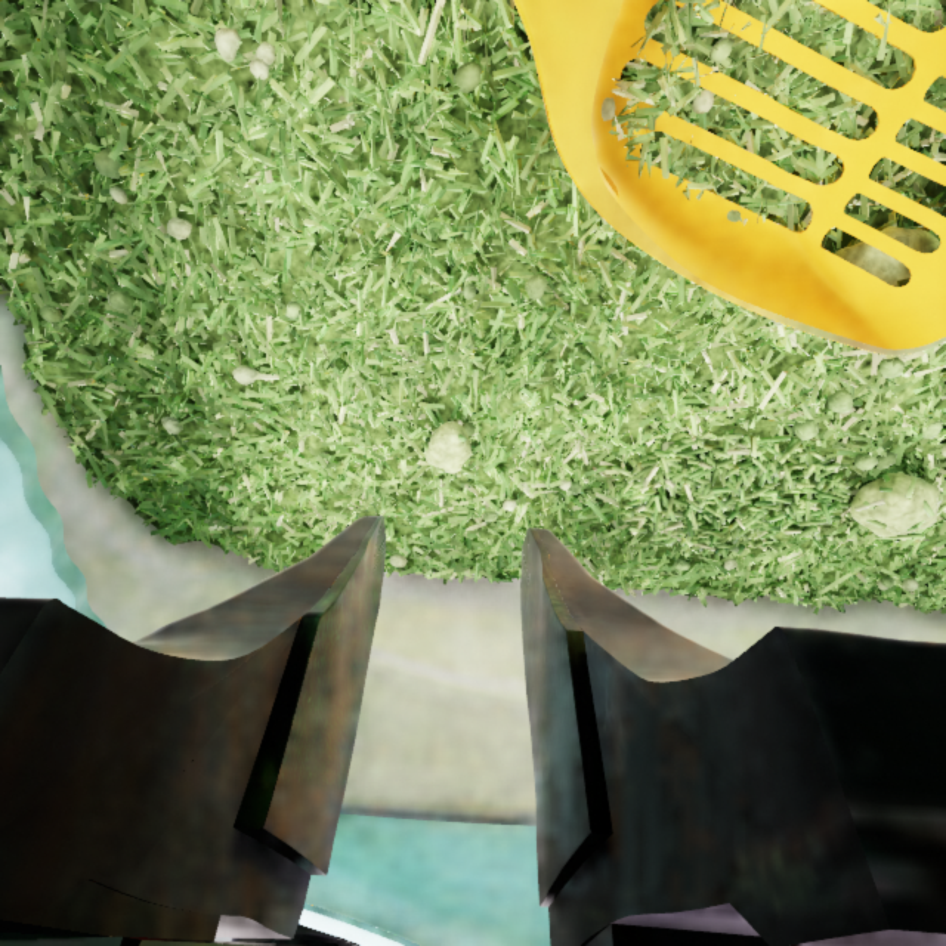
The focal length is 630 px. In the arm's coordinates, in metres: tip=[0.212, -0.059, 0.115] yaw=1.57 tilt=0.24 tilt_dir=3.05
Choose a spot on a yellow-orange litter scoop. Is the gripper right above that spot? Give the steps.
Yellow-orange litter scoop: at (590, 28)
Spot straight below the gripper: (460, 384)
Error right in the image ≈ 0.021 m
Error up in the image ≈ 0.090 m
Image right, in the arm's axes = (cos(yaw), sin(yaw)) = (cos(1.57), sin(1.57)) = (0.001, 1.000)
Image up, in the arm's axes = (-sin(yaw), cos(yaw)) = (-1.000, 0.001)
Move = error right * image right + error up * image up = 0.021 * (0.001, 1.000) + 0.090 * (-1.000, 0.001) = (-0.090, 0.021) m
Target = tip + move = (0.212, -0.059) + (-0.090, 0.021) = (0.122, -0.038) m
Length of the move = sqrt((-0.090)^2 + 0.021^2) = 0.092 m
Lined up (within 0.02 m)? 0.092 >= 0.02, so no
